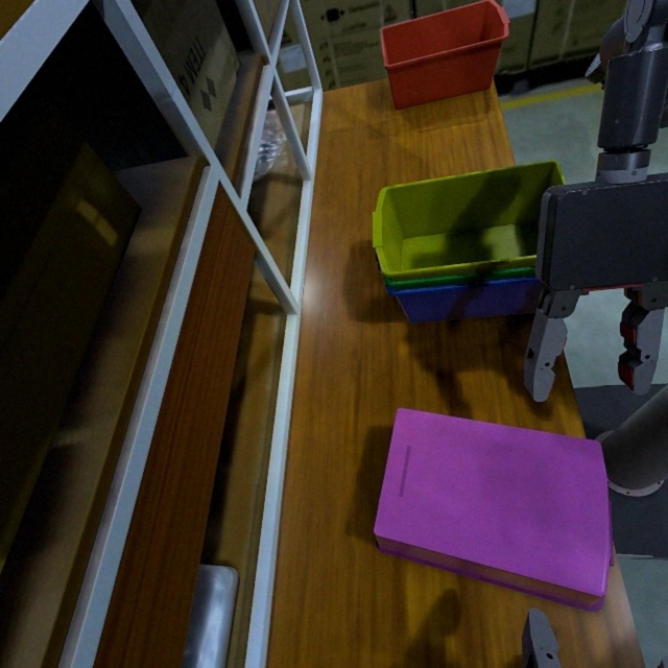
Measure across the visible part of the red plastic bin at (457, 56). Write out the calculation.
Real size ≈ 30.9 cm
Edge pixels: (386, 69), (505, 40)
Size in pixels = √((505 - 386)² + (69 - 40)²) = 122 px
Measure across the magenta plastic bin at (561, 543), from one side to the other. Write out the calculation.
Real size ≈ 23.9 cm
Edge pixels: (486, 582), (516, 427)
Size in pixels = √((516 - 486)² + (582 - 427)²) = 158 px
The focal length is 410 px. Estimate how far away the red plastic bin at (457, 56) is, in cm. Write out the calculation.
Distance = focal length · real size / size in pixels = 410 · 30.9 / 122 = 103.8 cm
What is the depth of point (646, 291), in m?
0.476
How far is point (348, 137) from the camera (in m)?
1.238
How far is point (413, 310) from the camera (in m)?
0.817
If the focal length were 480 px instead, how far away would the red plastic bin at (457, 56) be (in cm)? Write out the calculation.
Distance = focal length · real size / size in pixels = 480 · 30.9 / 122 = 121.6 cm
